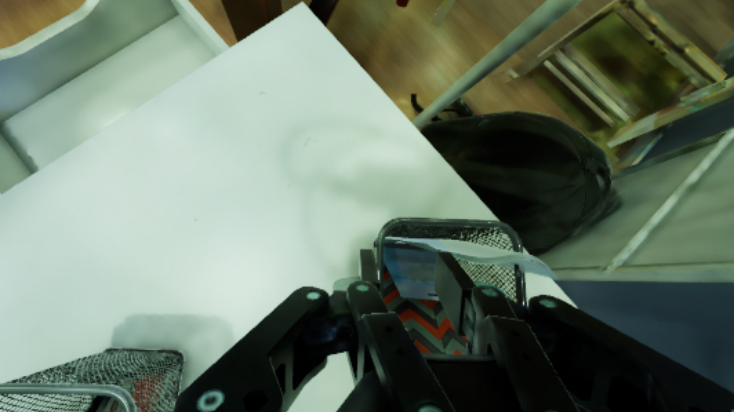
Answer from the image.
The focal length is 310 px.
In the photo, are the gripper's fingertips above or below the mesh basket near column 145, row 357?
The gripper's fingertips appear above the mesh basket near column 145, row 357 in the photo.
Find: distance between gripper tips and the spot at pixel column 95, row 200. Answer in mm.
294 mm, roughly.
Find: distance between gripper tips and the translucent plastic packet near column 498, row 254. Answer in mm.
58 mm, roughly.
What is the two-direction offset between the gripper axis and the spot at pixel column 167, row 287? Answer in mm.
Move 192 mm to the left and 71 mm down.
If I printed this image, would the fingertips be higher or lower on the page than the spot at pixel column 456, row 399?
In the image, the fingertips appear higher than the spot at pixel column 456, row 399.
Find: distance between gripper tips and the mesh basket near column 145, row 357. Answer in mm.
224 mm, roughly.
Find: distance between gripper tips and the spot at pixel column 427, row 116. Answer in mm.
436 mm, roughly.
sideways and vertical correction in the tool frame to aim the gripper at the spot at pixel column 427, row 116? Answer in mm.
The sideways and vertical offset from the gripper's axis to the spot at pixel column 427, row 116 is 111 mm to the right and 87 mm up.
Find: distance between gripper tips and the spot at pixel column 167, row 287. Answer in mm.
231 mm, roughly.
